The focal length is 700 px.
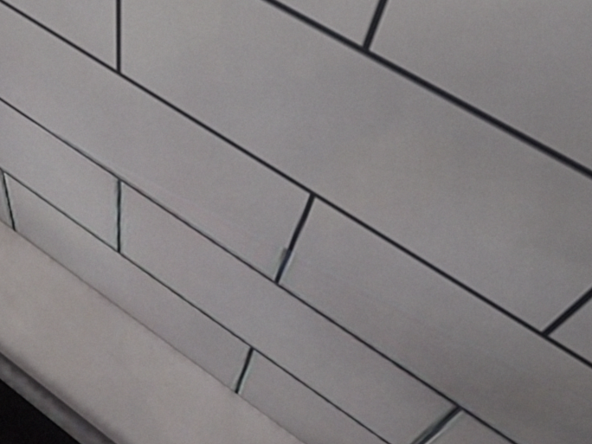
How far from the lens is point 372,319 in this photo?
159mm

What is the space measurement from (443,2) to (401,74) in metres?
0.01

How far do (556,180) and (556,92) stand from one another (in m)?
0.01

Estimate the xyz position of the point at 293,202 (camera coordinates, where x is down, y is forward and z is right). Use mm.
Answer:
(-4, 145, -1)

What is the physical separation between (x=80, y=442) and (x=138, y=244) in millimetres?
63

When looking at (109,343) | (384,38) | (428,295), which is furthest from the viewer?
(109,343)

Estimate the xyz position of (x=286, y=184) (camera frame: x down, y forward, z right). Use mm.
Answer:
(-8, 143, -2)

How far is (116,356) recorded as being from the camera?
8.96 inches

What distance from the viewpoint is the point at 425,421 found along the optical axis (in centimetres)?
17.6

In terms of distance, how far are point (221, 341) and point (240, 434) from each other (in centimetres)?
3.4

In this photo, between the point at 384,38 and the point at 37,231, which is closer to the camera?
the point at 384,38

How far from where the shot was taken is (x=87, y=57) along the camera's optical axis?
15.0 cm

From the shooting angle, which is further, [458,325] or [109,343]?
[109,343]

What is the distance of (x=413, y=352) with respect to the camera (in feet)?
0.52

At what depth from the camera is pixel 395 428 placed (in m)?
0.19

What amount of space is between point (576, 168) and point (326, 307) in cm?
7.4

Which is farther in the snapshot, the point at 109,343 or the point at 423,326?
the point at 109,343

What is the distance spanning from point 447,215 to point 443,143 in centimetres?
1.6

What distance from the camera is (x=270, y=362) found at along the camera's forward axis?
20.1 cm

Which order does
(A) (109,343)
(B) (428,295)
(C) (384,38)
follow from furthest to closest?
(A) (109,343) → (B) (428,295) → (C) (384,38)

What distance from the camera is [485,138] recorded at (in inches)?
4.30

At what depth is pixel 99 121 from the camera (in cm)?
16.5

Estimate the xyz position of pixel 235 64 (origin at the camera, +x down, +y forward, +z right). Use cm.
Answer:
(-2.9, 12.7, -1.1)
